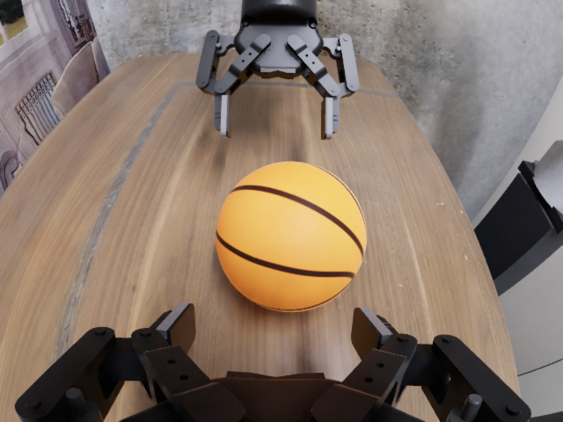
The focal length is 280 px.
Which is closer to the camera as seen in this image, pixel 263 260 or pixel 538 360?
pixel 263 260

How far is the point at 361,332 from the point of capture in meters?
0.123

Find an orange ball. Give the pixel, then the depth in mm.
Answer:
[296, 261], 158 mm

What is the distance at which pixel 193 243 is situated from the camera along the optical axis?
0.900ft

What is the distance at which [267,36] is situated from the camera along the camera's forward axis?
0.209 metres

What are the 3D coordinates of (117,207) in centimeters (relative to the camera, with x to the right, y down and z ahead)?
(-20.2, -0.4, 29.7)

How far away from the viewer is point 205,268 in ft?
0.842

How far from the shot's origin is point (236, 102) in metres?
0.464

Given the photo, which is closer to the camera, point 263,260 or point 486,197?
point 263,260

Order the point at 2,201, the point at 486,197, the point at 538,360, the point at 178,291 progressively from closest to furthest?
1. the point at 178,291
2. the point at 2,201
3. the point at 538,360
4. the point at 486,197

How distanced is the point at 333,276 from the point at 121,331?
19.6 cm

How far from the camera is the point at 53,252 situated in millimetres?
247

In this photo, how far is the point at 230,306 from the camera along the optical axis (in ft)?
0.768

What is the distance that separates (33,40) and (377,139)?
0.713 meters

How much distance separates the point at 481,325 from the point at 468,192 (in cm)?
107.3

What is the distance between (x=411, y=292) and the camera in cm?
24.9

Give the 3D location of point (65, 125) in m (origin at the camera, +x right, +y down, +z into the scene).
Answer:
(-0.442, -0.175, 0.422)

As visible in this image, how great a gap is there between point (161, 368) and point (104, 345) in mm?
32
